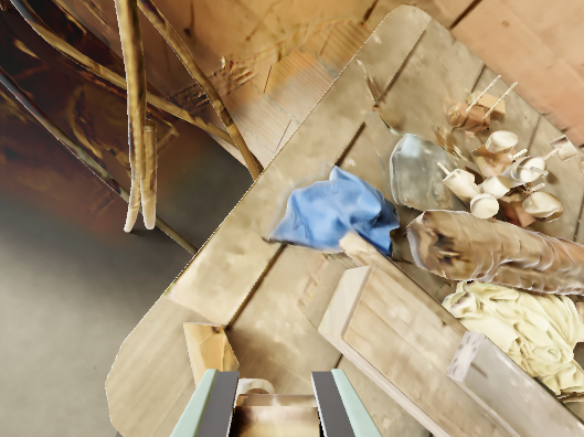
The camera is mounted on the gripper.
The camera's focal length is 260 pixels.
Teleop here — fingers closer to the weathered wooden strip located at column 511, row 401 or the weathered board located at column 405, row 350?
It's the weathered board that's closer.
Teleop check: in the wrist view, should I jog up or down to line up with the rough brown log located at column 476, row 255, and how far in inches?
Jog 1.2 in up.
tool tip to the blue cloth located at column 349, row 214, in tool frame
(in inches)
2.8 in right, 2.5 in up and 5.9 in forward to reach the blue cloth located at column 349, row 214.
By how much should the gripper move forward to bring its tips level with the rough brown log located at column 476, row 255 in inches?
Looks like 5.1 in.
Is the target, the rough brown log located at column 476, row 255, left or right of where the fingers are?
From what I can see, right.
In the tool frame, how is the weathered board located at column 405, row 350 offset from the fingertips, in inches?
The fingertips will meet the weathered board located at column 405, row 350 after a gripper-frame move of 3.9 in right, 1.4 in down and 3.7 in forward.
